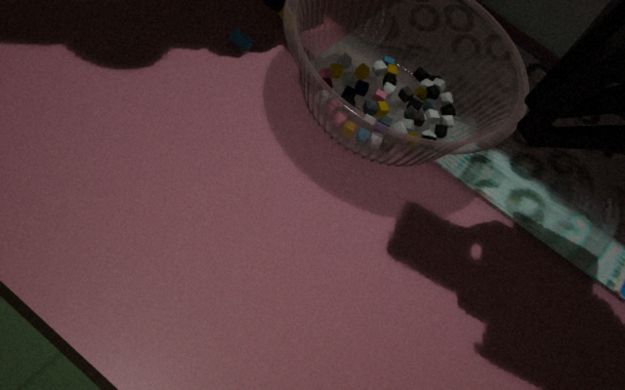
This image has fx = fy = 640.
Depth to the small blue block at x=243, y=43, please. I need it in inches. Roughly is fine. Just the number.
17

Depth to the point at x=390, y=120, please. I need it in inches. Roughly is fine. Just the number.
17

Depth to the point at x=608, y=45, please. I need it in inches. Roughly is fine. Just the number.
10

